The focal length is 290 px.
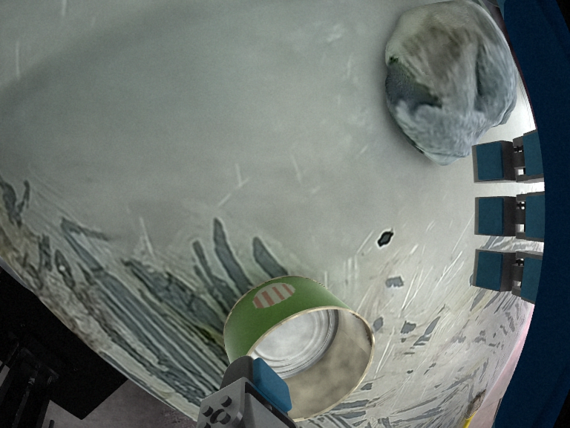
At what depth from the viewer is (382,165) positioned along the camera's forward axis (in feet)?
0.769

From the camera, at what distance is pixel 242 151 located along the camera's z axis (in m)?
0.193

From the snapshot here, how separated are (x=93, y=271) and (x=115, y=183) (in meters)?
0.062

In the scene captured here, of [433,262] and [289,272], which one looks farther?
[433,262]

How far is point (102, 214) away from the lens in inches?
6.55

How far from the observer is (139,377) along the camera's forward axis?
18.9cm

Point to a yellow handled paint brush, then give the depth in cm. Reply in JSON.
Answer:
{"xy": [477, 403], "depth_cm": 46.5}

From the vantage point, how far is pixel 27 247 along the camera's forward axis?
0.147 m

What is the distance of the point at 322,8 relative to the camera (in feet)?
0.642

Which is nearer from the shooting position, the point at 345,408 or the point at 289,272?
the point at 289,272

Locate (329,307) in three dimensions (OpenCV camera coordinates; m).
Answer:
(0.027, 0.056, 0.169)

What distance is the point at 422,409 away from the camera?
0.354 meters

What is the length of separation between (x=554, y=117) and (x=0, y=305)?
41.43 inches

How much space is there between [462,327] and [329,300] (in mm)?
282

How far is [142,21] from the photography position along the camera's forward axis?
0.501 ft

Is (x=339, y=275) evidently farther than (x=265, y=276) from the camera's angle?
Yes

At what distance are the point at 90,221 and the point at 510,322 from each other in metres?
0.677

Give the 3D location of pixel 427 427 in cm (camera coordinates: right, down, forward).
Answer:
(26.0, 39.0, 39.1)
